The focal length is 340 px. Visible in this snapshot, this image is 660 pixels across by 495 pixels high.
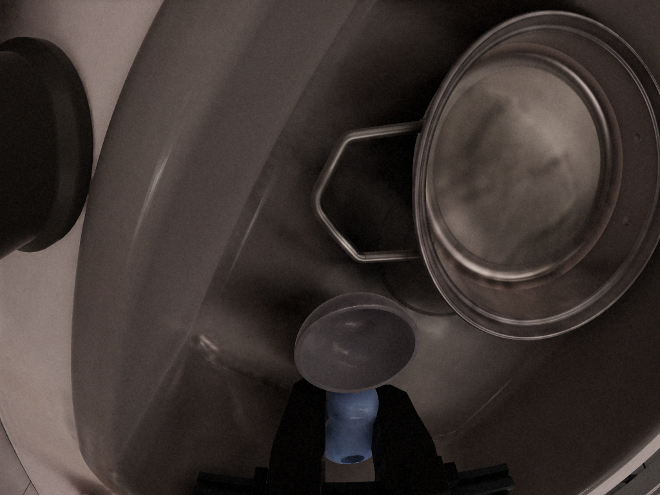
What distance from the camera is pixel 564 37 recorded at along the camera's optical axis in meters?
0.07

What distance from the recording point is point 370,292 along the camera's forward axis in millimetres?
122

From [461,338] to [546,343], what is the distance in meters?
0.05

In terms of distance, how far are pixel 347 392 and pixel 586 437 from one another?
10.3 cm

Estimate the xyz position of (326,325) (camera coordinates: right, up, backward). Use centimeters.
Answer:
(-0.1, -2.5, -10.4)

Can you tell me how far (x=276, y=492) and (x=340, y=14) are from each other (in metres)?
0.12

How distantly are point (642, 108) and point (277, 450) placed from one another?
15.9 centimetres

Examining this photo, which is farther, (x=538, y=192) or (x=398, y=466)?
(x=538, y=192)

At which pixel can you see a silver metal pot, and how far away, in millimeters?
[563, 225], 109 millimeters

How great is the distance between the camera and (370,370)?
105 millimetres

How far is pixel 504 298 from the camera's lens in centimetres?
10.8

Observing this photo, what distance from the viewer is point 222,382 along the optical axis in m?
0.13

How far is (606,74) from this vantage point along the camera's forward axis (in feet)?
0.24

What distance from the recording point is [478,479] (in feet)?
0.27

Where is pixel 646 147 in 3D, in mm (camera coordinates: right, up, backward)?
(111, 35, -77)

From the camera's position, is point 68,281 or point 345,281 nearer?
point 68,281

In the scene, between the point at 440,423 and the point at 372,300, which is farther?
the point at 440,423

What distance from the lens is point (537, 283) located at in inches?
4.47
